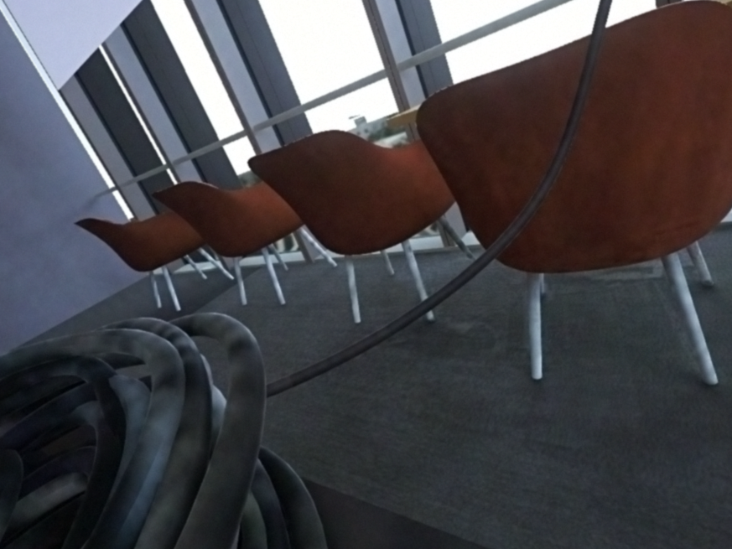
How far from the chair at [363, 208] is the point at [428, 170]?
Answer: The distance separating the point at [428, 170] and the chair at [363, 208] is roughly 26.0 cm.
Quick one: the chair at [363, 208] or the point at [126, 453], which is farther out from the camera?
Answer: Given the point at [126, 453] and the chair at [363, 208], the farther one from the lens is the chair at [363, 208].
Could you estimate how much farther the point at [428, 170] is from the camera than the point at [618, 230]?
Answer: The point at [428, 170] is farther from the camera than the point at [618, 230] by 62.3 cm.
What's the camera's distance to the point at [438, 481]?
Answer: The depth at the point at [438, 481] is 95.2 cm.
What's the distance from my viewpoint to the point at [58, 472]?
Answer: Relative to the camera, the point at [58, 472] sits at a depth of 11.0 cm.
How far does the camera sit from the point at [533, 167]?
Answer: The point at [533, 167] sits 74.4 cm from the camera.
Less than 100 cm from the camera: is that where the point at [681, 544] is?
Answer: Yes
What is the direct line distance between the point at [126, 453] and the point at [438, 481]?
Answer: Measured point to point, the point at [126, 453] and the point at [438, 481] are 99.8 cm apart.
